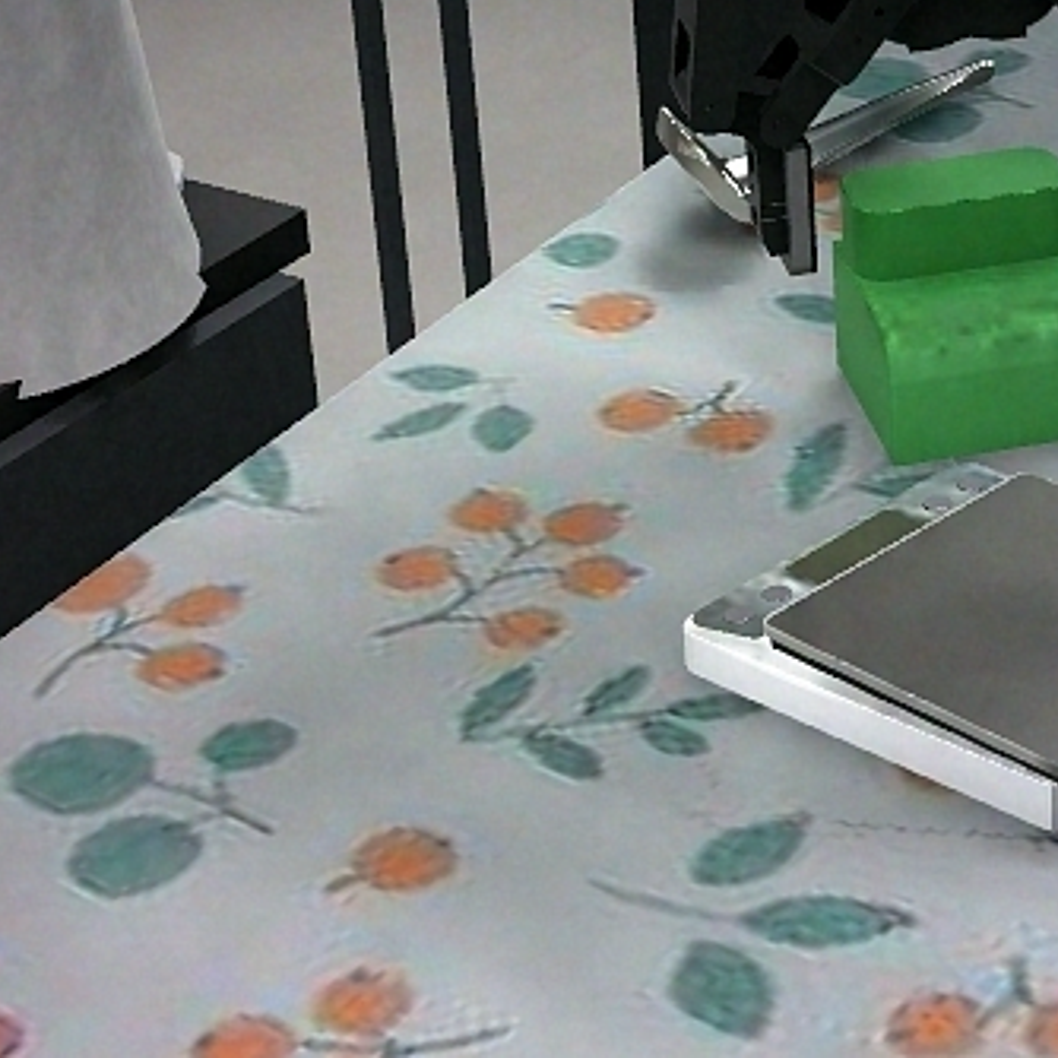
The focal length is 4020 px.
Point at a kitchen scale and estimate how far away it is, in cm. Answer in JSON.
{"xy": [872, 631], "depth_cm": 94.3}
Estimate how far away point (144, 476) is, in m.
1.13
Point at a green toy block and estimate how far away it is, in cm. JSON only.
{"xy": [974, 296], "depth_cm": 105.4}
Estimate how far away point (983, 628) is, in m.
0.94
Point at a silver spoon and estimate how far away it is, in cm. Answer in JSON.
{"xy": [834, 140], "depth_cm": 122.0}
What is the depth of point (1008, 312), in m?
1.05
